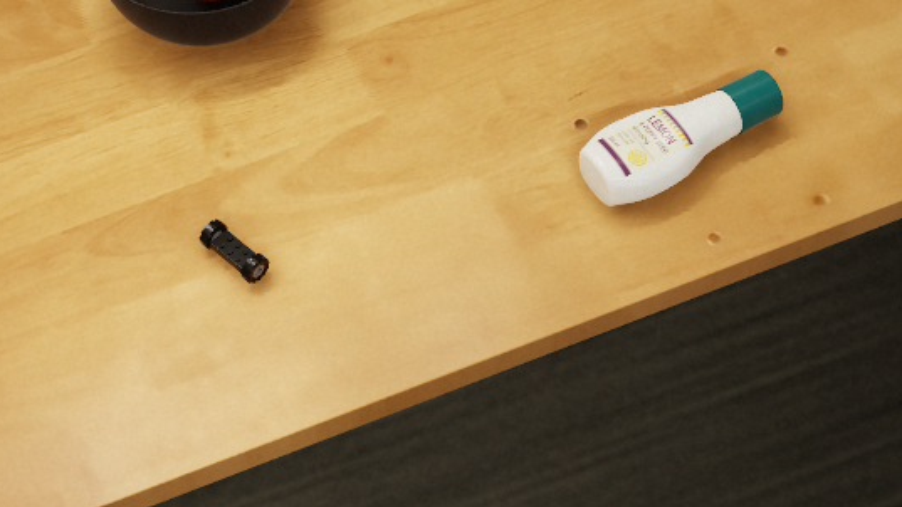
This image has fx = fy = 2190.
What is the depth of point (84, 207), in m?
1.556
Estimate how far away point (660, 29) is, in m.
1.606
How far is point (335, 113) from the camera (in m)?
1.585
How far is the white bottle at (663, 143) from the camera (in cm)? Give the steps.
Actual span ≈ 11.7 cm
Opposite edges: (586, 182), (737, 107)
Apparent span = √((737 - 586)² + (182 - 107)²) = 169 px
Depth = focal length × actual span / apparent span = 2190 × 11.7 / 169 = 151.6 cm
